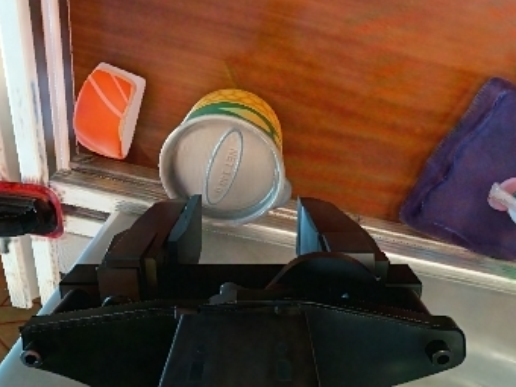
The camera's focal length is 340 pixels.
Prompt: Compute the lateral displacement of the spot at <308, 169> from the center of the fingertips. Say it as you would aloud.
Response: thirty-eight millimetres right

Prompt: If the end effector travels 32 millimetres straight along where it's pointed, does it stop short of the container at <251, 166>?
Response: yes

Prompt: Vertical misalignment, gripper frame, to the container at <251, 166>: how much and which way? Say it as you would aloud.
Response: ten millimetres up

